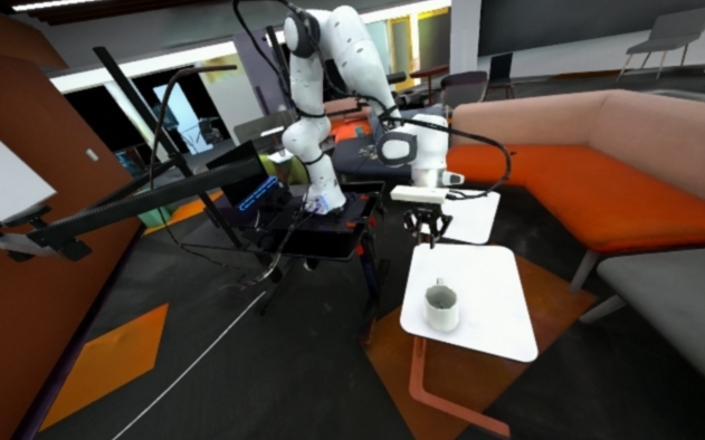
Operator: Tell me how far into the scene the white cup located at 448,324 sits, measured from the camera. Use inches.
Robot: Around 25.2 inches.
Operator: What's farther from the viewpoint: pixel 378,412 or pixel 496,180?
Robot: Pixel 496,180.
Operator: Estimate the real-world distance between pixel 526,319 and the white cup located at 448,324. Use inches.
Robot: Around 8.7 inches.
Operator: Please verify whether the lens is less than 100 inches from pixel 213,395. Yes or no?
Robot: Yes.
Operator: Camera distance of pixel 468,438? Use inches.
Robot: Around 35.8 inches.
Operator: What's the depth to pixel 526,319? Use inches.
Robot: Around 25.0 inches.
Operator: In this picture, how far from the camera is pixel 676,367? Use inches.
Robot: Around 36.8 inches.
Operator: How long would a straight line from pixel 496,180 to pixel 468,438 be? Use inches.
Robot: Around 59.4 inches.
